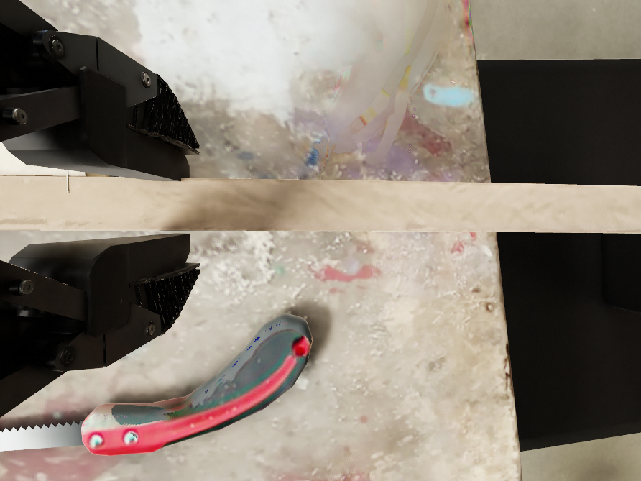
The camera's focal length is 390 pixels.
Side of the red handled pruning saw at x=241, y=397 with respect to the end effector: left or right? Right
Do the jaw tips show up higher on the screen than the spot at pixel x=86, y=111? No
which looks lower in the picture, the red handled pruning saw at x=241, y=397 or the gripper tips The red handled pruning saw at x=241, y=397
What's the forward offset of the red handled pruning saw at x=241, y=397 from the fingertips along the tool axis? 3.8 cm
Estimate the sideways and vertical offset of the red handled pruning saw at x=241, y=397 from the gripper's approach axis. 1.6 cm to the right and 11.6 cm down
